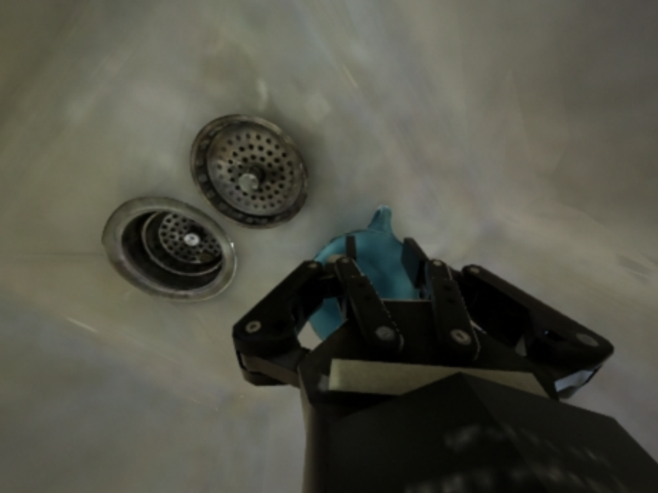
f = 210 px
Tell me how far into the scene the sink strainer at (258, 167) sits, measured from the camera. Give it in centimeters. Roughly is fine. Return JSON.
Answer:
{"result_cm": 17}
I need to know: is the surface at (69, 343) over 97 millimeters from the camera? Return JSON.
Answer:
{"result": true}
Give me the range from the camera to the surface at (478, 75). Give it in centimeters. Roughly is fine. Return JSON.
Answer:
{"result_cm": 11}
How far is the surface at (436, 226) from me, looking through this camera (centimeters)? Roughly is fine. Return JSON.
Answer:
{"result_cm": 22}
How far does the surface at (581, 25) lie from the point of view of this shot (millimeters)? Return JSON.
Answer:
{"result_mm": 65}
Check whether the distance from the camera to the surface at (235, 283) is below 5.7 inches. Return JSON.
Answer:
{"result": false}
